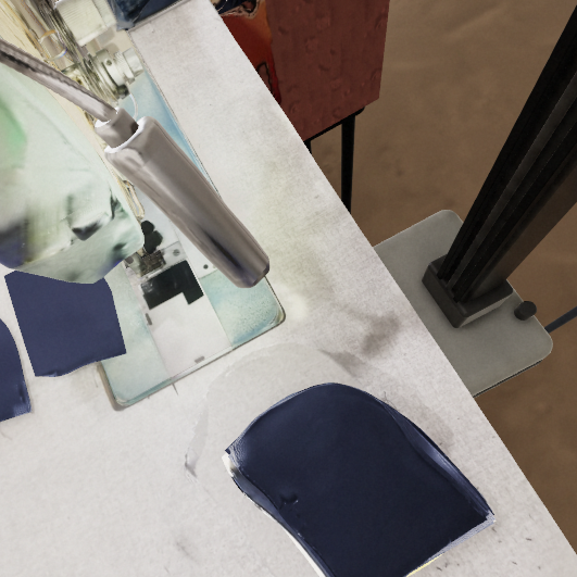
What depth does the camera see the point at (x=221, y=227) at? Measure in centimetres.
Answer: Maybe 19 cm.
how far away is the sewing machine plate near (x=192, y=337) from the camera in this shot
Measure in centimetres.
Answer: The depth is 36 cm.
What's the length of the vector from the sewing machine plate near (x=192, y=337) to the point at (x=380, y=442)? Measure in centimetres.
Answer: Approximately 21 cm.
Which one's further back, the point at (x=280, y=11) or the point at (x=380, y=442)?
Answer: The point at (x=280, y=11), it's more distant.
